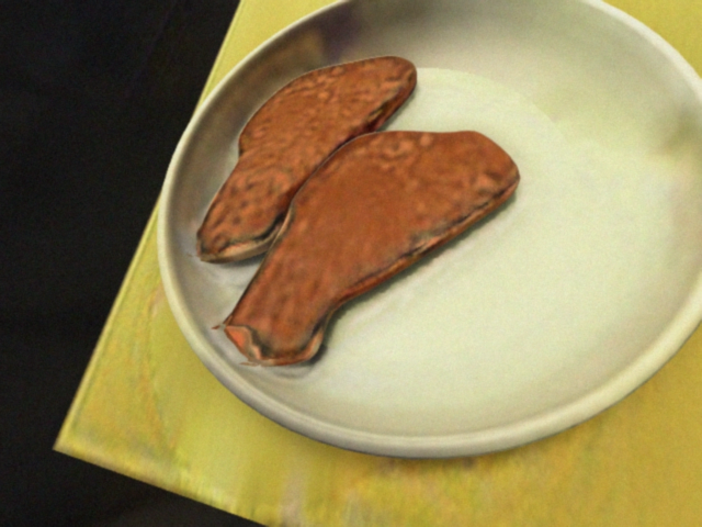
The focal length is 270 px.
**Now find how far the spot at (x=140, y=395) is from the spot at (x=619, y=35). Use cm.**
Somewhere around 25.2 cm.

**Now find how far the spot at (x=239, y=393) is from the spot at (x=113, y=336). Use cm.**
Somewhere around 10.9 cm.

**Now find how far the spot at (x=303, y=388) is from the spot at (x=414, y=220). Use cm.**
Somewhere around 7.7 cm.

